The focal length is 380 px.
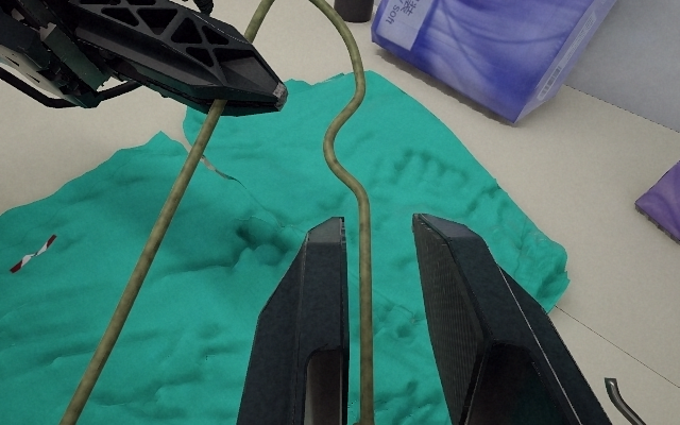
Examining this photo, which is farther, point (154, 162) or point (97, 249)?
point (154, 162)

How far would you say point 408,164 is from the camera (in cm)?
37.3

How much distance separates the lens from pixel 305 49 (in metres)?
0.546

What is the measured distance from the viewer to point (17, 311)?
23.0 centimetres

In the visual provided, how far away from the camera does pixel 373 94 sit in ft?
1.502

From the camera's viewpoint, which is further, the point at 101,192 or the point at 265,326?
the point at 101,192

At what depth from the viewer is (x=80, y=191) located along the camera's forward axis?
12.16 inches

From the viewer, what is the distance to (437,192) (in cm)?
34.8

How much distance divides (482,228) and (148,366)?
10.50 inches

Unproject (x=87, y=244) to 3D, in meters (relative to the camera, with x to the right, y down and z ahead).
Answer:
(-0.181, 0.023, 0.275)

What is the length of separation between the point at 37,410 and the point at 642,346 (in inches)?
15.06

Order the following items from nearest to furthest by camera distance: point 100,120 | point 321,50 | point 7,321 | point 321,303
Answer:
point 321,303, point 7,321, point 100,120, point 321,50

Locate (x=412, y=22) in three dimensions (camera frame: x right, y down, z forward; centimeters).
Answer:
(9.2, -24.1, 48.6)

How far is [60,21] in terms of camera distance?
134 millimetres

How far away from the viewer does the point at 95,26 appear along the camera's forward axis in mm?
135

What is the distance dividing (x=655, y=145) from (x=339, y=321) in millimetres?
576

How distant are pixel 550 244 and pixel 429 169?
0.124 meters

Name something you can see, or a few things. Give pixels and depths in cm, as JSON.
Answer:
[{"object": "olive hanger", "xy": [356, 102], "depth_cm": 14.2}]
